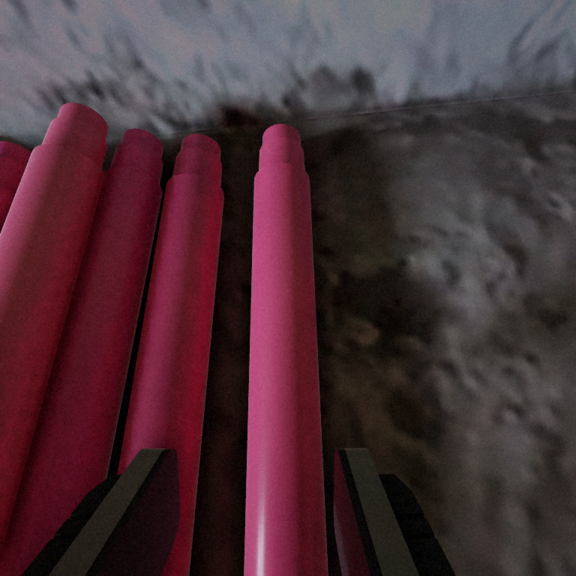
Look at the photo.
In this image, the depth of the point at (79, 430) is roughly 104 millimeters.
The gap between the jaw tips and the pink tube seen at (268, 538) is about 31 millimeters.
The gripper's remaining advance to be level with the point at (313, 425) is 34 millimeters.
Relative to the jaws, the side-to-side position of the point at (28, 532) is 65 millimeters left.
The camera's distance to the point at (28, 532) comes out to 93 millimeters.
The lateral offset of the point at (79, 430) from the gripper fingertips is 58 millimeters left.
